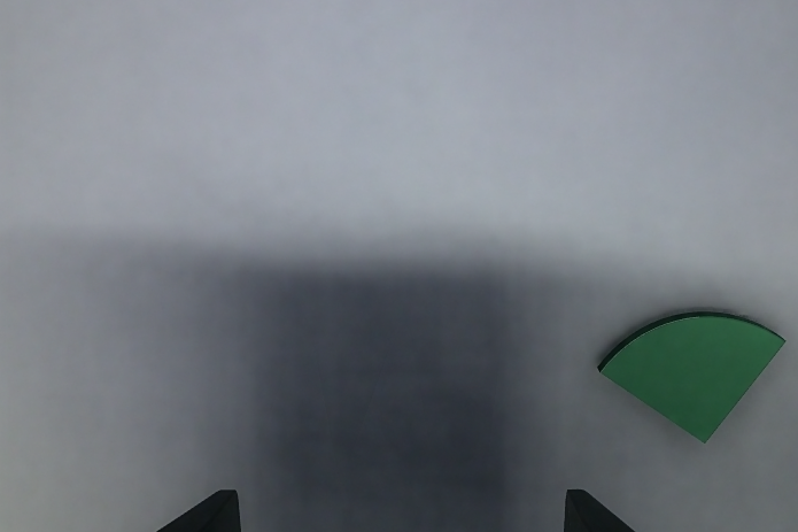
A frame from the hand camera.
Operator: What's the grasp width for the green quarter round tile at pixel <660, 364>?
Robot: 2.3 cm
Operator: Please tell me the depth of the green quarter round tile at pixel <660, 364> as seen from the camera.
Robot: 19.7 cm
